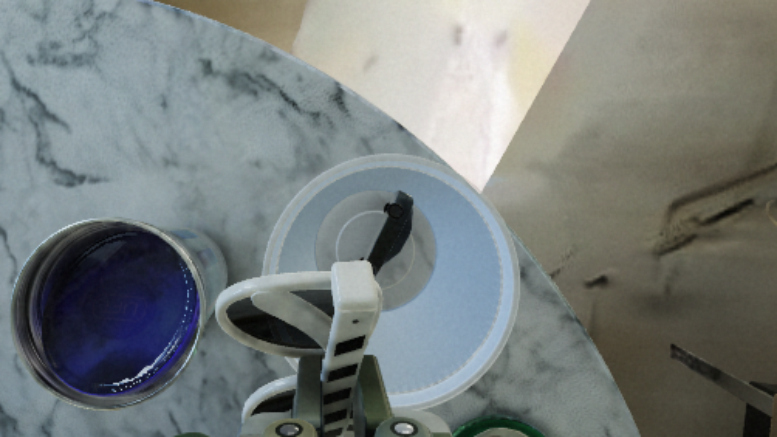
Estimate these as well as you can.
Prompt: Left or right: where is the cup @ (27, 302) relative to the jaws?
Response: Left

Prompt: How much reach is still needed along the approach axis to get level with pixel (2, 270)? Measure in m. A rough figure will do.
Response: About 0.24 m

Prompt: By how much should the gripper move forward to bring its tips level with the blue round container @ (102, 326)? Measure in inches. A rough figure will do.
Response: About 5 in

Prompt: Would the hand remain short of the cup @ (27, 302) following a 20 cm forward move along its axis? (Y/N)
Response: N

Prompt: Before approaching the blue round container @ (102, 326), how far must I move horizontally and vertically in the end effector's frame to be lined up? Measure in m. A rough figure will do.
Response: 0.12 m to the left, then 0.03 m down

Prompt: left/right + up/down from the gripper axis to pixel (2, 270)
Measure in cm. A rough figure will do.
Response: 24 cm to the left, then 3 cm down

